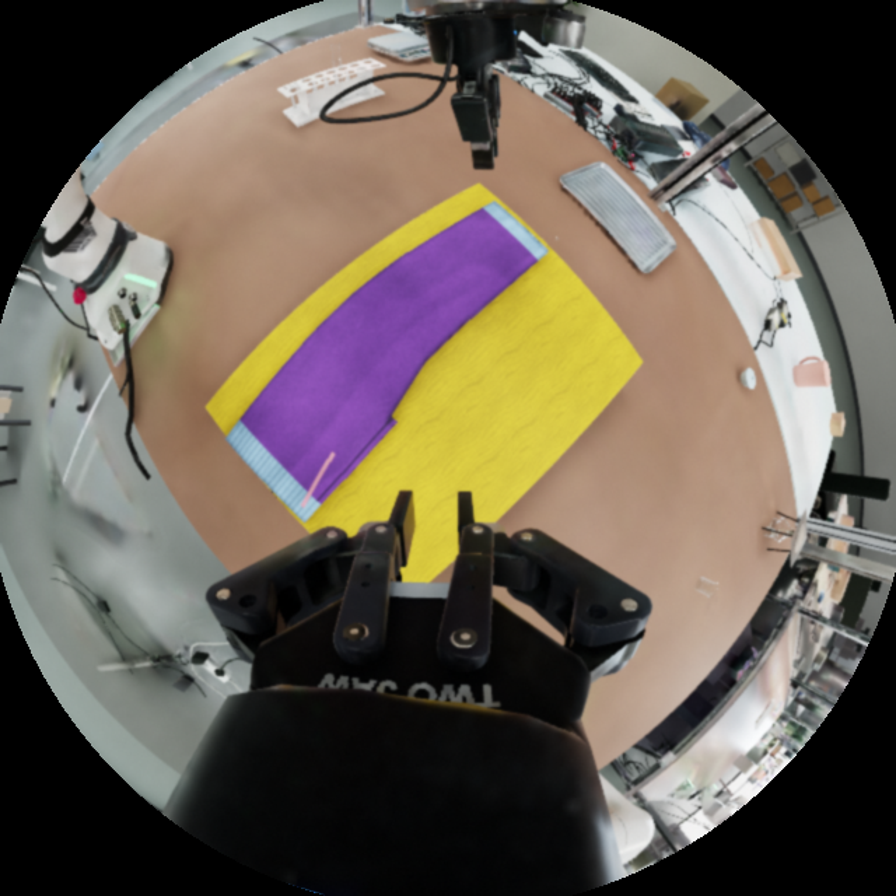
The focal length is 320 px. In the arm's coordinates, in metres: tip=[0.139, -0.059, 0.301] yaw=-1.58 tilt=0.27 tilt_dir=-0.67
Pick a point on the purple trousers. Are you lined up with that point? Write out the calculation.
Purple trousers: pixel (364, 384)
Where the gripper would land: (420, 466)
Gap right in the picture ≈ -0.061 m
Gap up in the picture ≈ 0.095 m
Picture right, in the arm's axes = (cos(yaw), sin(yaw)) = (cos(-1.58), sin(-1.58)) = (-0.009, -1.000)
Picture up, in the arm's axes = (-sin(yaw), cos(yaw)) = (1.000, -0.009)
Move = gap right * picture right + gap up * picture up = -0.061 * (-0.009, -1.000) + 0.095 * (1.000, -0.009) = (0.096, 0.060) m
Target = tip + move = (0.139, -0.059) + (0.096, 0.060) = (0.235, 0.001) m
Length of the move = sqrt(0.096^2 + 0.060^2) = 0.113 m
Lined up (within 0.02 m)? 0.113 >= 0.02, so no
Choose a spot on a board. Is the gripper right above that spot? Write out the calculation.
Board: pixel (560, 356)
Where the gripper would land: (420, 466)
Gap right in the picture ≈ 0.181 m
Gap up in the picture ≈ 0.135 m
Picture right, in the arm's axes = (cos(yaw), sin(yaw)) = (cos(-1.58), sin(-1.58)) = (-0.009, -1.000)
Picture up, in the arm's axes = (-sin(yaw), cos(yaw)) = (1.000, -0.009)
Move = gap right * picture right + gap up * picture up = 0.181 * (-0.009, -1.000) + 0.135 * (1.000, -0.009) = (0.133, -0.182) m
Target = tip + move = (0.139, -0.059) + (0.133, -0.182) = (0.272, -0.241) m
Length of the move = sqrt(0.133^2 + (-0.182)^2) = 0.225 m
Lined up (within 0.02 m)? 0.225 >= 0.02, so no
